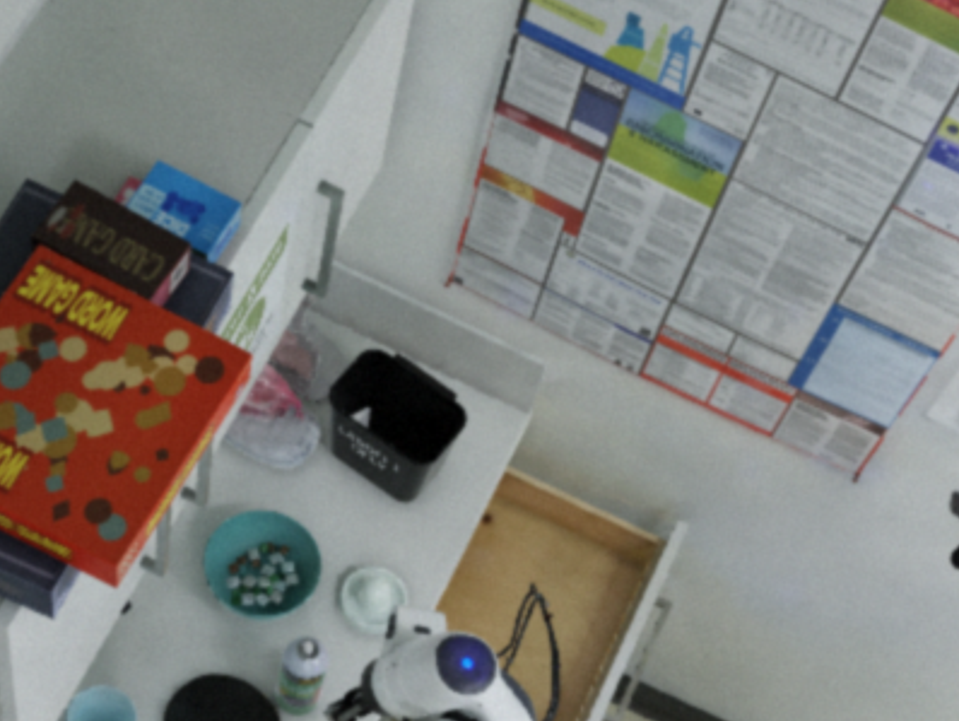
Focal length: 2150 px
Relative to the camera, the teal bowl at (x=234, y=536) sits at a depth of 10.4ft.
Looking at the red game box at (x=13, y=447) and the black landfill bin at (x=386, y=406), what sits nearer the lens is the red game box.
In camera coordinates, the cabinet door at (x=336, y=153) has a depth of 8.5ft.
